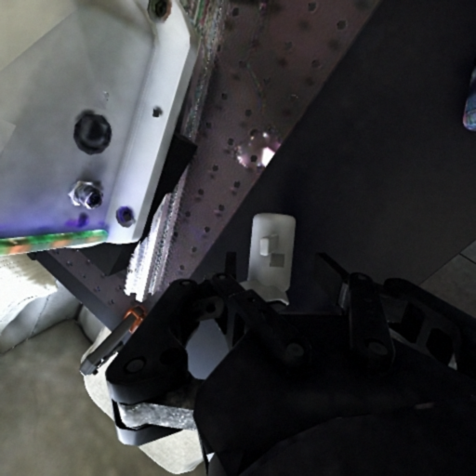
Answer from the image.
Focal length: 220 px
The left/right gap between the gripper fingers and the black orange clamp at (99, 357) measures 0.187 m left.
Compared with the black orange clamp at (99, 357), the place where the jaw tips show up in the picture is higher.
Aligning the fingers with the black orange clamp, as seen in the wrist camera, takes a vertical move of 0.142 m down.
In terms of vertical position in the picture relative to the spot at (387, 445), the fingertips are further up.
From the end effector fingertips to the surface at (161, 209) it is 0.106 m.
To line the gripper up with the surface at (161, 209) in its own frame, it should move 0.094 m left and 0.032 m up.
